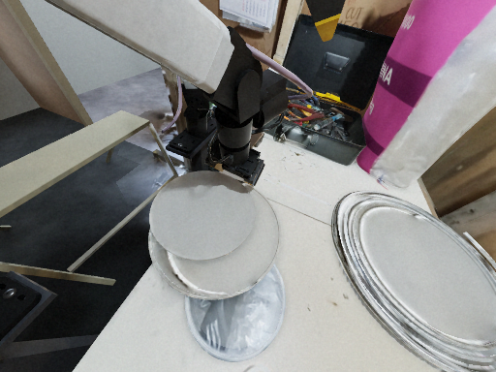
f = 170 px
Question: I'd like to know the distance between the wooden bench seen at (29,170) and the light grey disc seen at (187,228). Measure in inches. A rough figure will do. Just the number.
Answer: 38

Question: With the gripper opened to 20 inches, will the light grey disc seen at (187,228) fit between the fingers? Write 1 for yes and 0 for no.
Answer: 1

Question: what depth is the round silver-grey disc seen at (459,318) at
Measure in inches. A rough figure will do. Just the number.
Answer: 11

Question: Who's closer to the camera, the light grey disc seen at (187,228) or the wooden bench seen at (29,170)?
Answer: light grey disc

